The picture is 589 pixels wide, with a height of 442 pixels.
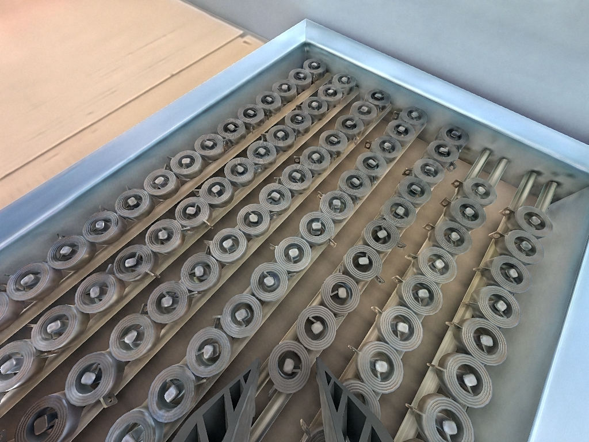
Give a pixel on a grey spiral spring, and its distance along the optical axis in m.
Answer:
(279, 376), 0.104 m

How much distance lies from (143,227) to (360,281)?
0.14 m

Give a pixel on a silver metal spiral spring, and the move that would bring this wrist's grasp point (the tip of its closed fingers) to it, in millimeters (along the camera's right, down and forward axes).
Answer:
(299, 263), offset (6, -51, 17)

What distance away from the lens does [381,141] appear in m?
0.17

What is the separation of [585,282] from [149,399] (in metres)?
0.22

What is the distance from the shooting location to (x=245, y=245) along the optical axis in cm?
13.2

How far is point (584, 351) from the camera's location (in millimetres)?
100

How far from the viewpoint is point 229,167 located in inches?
6.16

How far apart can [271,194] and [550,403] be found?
16.3 cm

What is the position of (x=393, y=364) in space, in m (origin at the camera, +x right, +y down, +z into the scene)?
(0.048, 0.069, 0.107)

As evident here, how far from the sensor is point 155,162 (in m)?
0.16

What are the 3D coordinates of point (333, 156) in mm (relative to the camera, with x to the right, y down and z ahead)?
(29, -48, 167)

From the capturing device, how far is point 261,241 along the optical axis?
142 millimetres

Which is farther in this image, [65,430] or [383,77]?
[383,77]

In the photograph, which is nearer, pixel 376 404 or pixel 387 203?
pixel 376 404

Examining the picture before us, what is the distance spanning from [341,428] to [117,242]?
15.4cm

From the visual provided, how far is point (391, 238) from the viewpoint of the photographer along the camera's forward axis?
134 mm

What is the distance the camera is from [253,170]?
0.15 metres

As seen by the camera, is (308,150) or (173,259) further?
(308,150)
